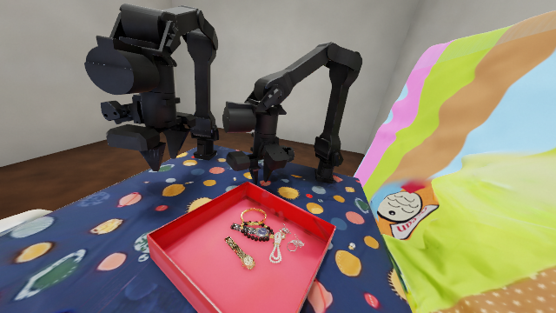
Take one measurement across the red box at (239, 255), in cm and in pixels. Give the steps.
True span ≈ 26.2 cm
Opposite edges: (171, 221), (309, 290)
Apparent span = √((309 - 171)² + (290 - 221)²) = 154 px
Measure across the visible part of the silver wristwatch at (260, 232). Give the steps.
True span ≈ 5.2 cm
Opposite edges: (245, 231), (270, 233)
Apparent span = √((270 - 245)² + (233 - 231)²) = 25 px
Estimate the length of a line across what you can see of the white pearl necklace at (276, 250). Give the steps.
True span ≈ 6.5 cm
Opposite edges: (274, 263), (280, 232)
Apparent span = √((280 - 274)² + (263 - 232)²) = 32 px
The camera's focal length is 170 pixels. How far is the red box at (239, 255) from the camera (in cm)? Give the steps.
Depth = focal length × true span / apparent span = 170 × 26.2 / 154 = 28.9 cm
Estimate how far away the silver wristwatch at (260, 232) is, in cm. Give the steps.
Depth = focal length × true span / apparent span = 170 × 5.2 / 25 = 35.4 cm
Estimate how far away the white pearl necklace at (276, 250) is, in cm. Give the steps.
Depth = focal length × true span / apparent span = 170 × 6.5 / 32 = 34.5 cm
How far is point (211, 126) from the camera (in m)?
0.589
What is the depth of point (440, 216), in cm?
38.2
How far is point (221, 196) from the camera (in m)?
0.388
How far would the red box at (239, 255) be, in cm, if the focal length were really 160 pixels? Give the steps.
Depth = focal length × true span / apparent span = 160 × 26.2 / 154 = 27.2 cm
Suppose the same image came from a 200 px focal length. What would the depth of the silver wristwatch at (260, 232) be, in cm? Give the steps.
Depth = focal length × true span / apparent span = 200 × 5.2 / 25 = 41.6 cm
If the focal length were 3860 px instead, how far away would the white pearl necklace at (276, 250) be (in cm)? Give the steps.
Depth = focal length × true span / apparent span = 3860 × 6.5 / 32 = 784.1 cm
